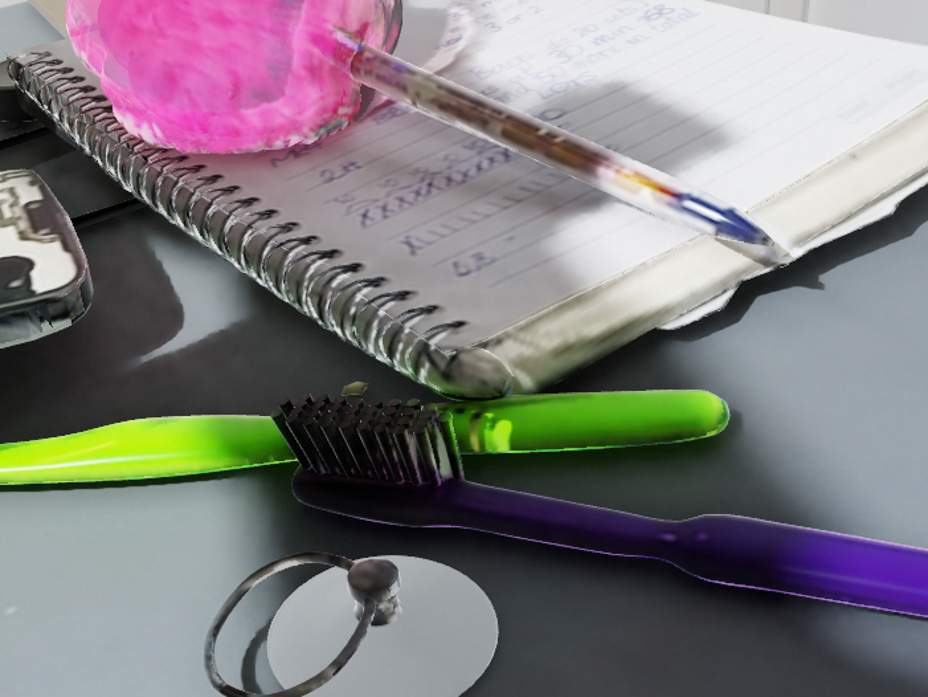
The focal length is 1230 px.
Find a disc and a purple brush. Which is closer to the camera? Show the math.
Disc: at (375, 663), depth: about 17.3 cm
Purple brush: at (401, 468), depth: about 19.8 cm
Depths: 17.3 < 19.8
Closer to the camera: disc
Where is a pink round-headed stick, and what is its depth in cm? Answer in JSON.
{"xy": [322, 68], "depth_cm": 27.8}
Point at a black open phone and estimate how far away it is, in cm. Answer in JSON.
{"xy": [3, 228], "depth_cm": 26.8}
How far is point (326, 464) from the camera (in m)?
0.203
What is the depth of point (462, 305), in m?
0.227
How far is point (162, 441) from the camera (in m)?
0.218
